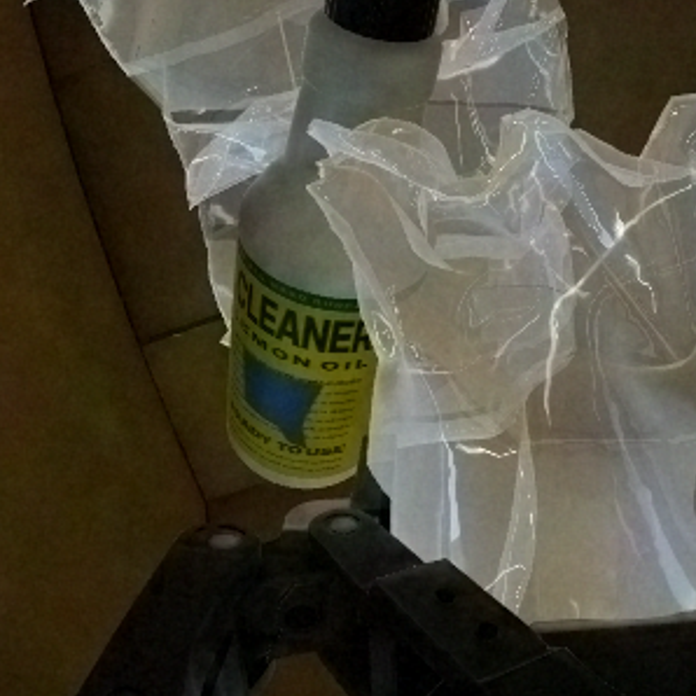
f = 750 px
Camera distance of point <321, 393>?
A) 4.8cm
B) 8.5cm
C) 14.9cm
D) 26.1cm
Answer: D) 26.1cm
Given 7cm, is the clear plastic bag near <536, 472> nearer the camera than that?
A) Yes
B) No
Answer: B) No
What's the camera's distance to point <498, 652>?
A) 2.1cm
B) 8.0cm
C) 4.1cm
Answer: B) 8.0cm
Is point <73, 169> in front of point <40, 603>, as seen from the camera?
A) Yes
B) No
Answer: B) No
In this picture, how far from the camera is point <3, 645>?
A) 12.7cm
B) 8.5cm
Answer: A) 12.7cm
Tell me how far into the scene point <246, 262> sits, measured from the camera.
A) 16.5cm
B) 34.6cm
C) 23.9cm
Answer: C) 23.9cm
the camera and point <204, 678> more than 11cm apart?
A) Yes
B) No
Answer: B) No
